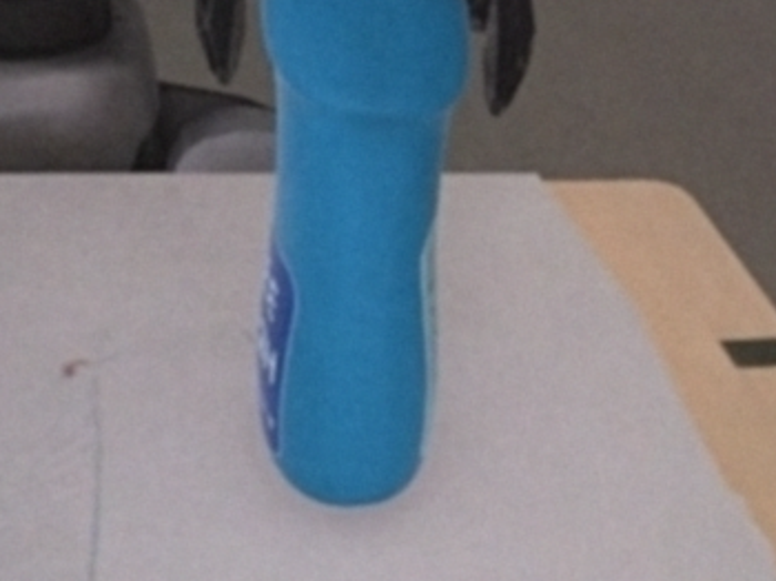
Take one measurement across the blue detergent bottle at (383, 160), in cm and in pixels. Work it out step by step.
Actual span ≈ 4.8 cm
Edges: (277, 159), (443, 162)
Span in pixels = √((443 − 277)² + (162 − 159)²) = 166 px
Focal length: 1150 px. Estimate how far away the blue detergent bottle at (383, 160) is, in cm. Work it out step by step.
Distance from the camera = focal length × actual span ÷ span in pixels = 1150 × 4.8 ÷ 166 = 33.3 cm
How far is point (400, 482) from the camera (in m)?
0.372
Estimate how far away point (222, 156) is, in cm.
61.6
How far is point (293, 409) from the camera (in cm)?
34.9
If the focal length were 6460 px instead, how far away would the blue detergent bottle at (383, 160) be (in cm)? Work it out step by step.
Distance from the camera = focal length × actual span ÷ span in pixels = 6460 × 4.8 ÷ 166 = 186.8 cm
